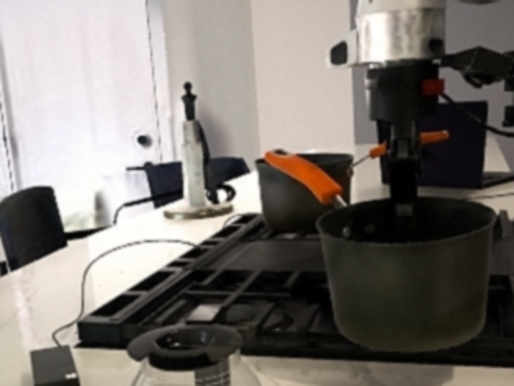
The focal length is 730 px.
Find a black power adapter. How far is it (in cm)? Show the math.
Position in the image: (56, 367)
Endpoints: (33, 382), (78, 375)
Span in the image = sqrt((78 - 33)^2 + (382 - 375)^2) = 46 px
True span: about 4.6 cm
Depth = focal length * true span / span in the image = 730 * 4.6 / 46 = 73.0 cm
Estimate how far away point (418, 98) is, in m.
0.730
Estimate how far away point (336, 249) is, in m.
0.684
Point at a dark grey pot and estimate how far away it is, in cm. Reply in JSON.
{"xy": [429, 298], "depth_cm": 65.4}
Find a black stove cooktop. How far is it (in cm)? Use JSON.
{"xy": [256, 280], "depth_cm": 107.9}
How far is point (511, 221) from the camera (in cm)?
141.9
